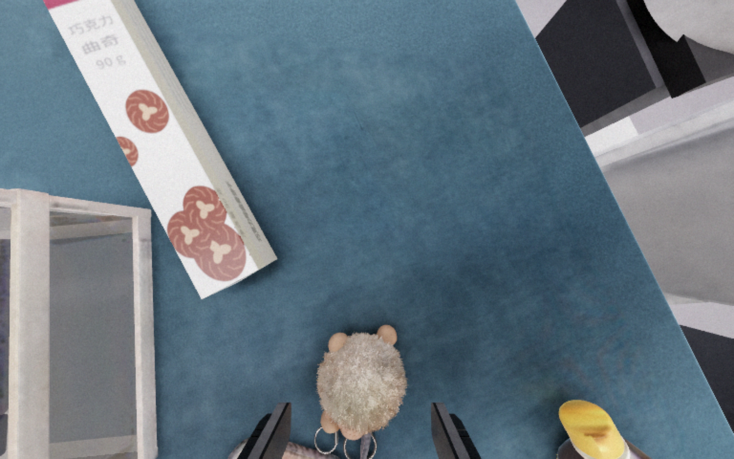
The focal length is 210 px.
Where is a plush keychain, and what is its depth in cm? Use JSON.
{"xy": [351, 376], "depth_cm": 14.4}
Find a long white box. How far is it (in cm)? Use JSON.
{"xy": [140, 87], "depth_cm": 15.7}
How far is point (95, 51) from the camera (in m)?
0.156
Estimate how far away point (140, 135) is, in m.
0.153
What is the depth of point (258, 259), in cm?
15.9
